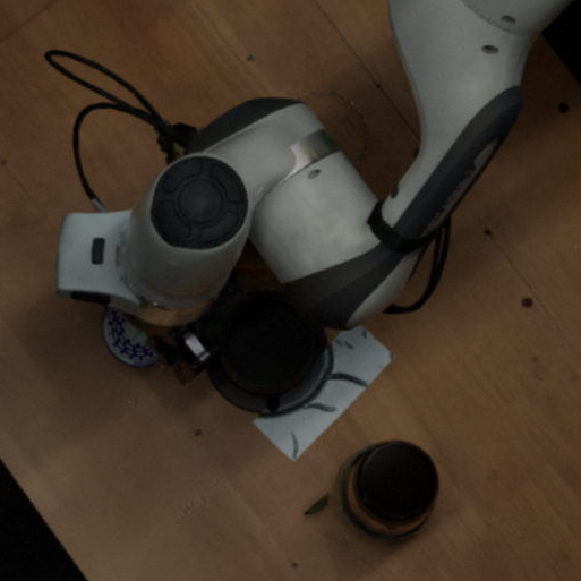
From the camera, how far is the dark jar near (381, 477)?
2.31 m

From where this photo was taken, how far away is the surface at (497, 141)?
2.05 m

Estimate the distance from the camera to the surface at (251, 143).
2.11 m

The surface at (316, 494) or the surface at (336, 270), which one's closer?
The surface at (336, 270)

